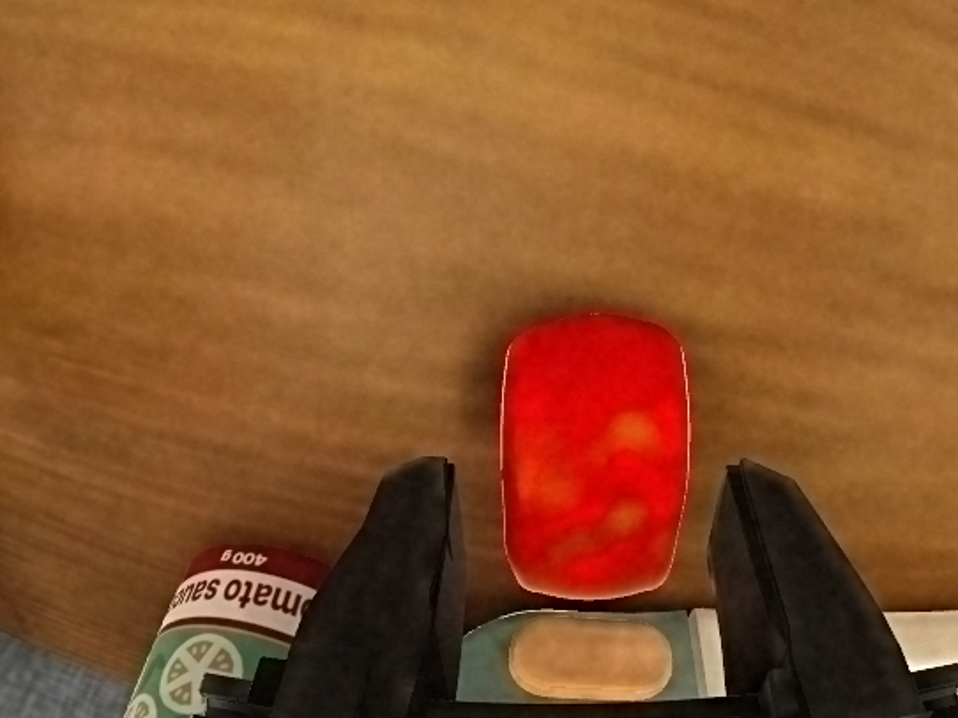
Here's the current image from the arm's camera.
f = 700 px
The red toy at (598, 374) — how wide is it in reality? Answer in a sentence.
Answer: I'd say 0.028 metres.
Find the distance between the red toy at (598, 374) and the camera. Answer in a sentence.
Answer: It's 0.101 metres away.
